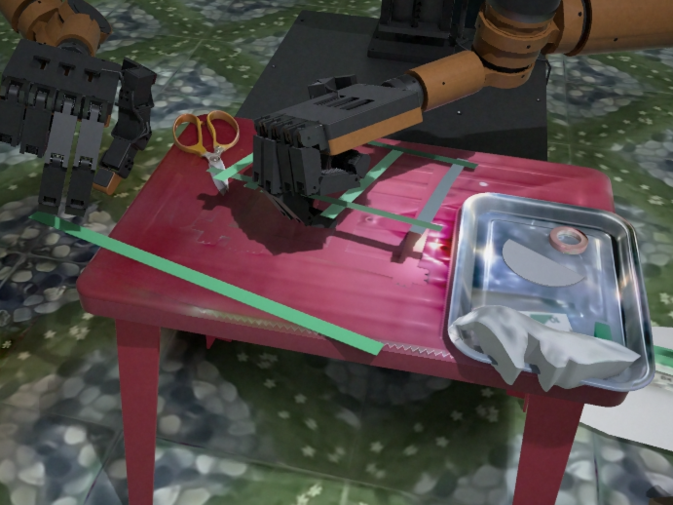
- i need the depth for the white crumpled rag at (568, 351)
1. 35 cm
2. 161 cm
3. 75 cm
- 3
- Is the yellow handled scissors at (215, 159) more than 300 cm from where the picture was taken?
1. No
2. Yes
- 1
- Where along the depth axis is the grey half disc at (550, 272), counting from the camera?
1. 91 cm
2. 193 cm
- 1
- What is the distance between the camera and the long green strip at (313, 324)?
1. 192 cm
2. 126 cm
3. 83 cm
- 3
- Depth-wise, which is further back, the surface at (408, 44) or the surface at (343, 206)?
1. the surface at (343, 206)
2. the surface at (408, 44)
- 2
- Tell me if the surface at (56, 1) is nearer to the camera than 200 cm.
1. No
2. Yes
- 2
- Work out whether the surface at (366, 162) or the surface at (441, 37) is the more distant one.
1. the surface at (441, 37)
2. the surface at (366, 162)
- 1
